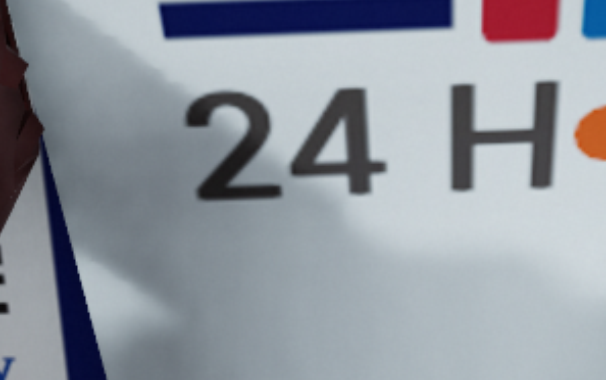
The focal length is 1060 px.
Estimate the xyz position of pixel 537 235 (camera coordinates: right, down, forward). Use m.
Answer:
(0.018, 0.004, 0.082)

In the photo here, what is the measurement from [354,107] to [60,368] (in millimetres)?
54

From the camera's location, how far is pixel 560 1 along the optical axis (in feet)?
0.231

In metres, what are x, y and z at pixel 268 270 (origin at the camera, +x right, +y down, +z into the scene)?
(-0.003, 0.006, 0.085)

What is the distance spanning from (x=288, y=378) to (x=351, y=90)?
0.096ft

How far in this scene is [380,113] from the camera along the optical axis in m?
0.076

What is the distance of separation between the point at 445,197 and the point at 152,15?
0.025 metres

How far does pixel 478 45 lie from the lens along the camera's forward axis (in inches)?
2.87

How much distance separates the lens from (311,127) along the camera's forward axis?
7.8 cm

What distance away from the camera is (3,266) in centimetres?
11.1

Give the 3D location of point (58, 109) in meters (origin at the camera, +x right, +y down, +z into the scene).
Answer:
(-0.018, -0.006, 0.078)

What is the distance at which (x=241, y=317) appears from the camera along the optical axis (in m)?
0.088

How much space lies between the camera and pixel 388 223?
8.2cm

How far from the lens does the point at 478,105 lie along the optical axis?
0.075m

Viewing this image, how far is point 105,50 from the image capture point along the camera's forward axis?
75mm

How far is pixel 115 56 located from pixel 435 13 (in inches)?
0.89
